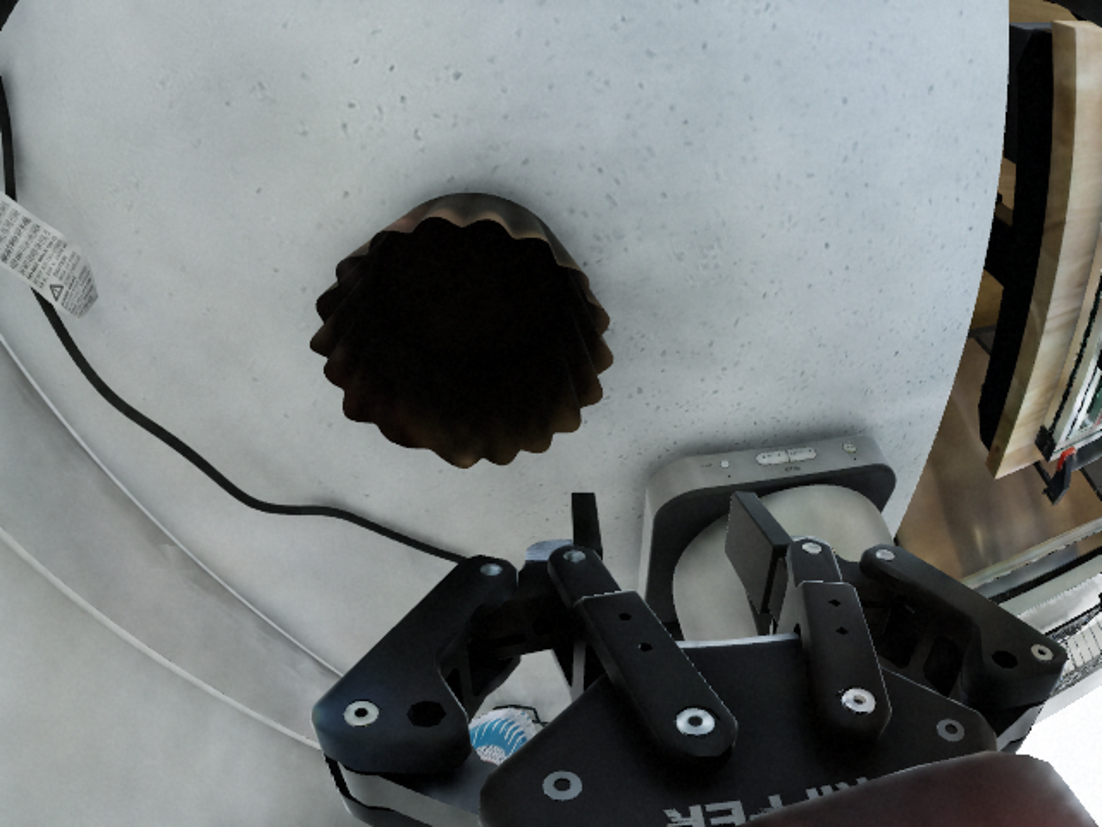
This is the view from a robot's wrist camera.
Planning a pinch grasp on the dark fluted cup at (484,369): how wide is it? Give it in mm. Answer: approx. 125 mm
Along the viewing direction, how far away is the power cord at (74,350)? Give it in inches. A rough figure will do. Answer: approx. 9 in
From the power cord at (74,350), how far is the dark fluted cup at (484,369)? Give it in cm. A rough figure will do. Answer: approx. 24 cm
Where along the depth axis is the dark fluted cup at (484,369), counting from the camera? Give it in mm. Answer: approx. 280 mm
